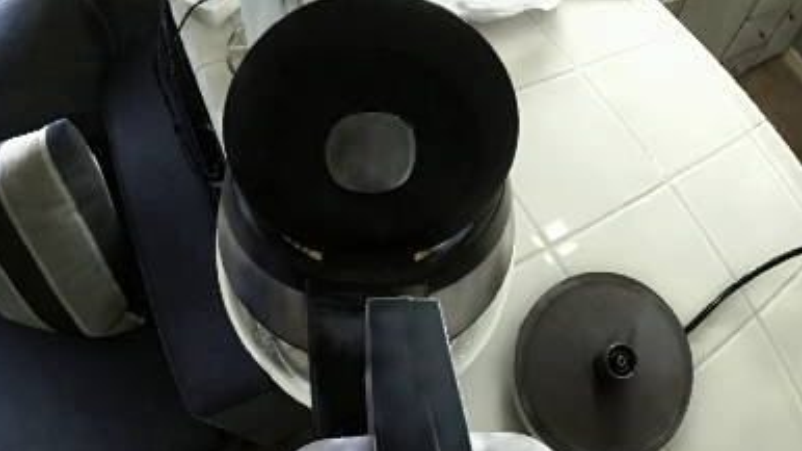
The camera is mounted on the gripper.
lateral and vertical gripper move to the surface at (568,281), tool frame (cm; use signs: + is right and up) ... (16.2, -16.5)
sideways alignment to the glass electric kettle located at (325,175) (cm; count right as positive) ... -1.4
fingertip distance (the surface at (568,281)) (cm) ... 32.6
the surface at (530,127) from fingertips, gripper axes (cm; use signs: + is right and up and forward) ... (16.7, -9.6, 37.4)
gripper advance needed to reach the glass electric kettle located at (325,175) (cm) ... 7.5
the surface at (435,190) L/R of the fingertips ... right
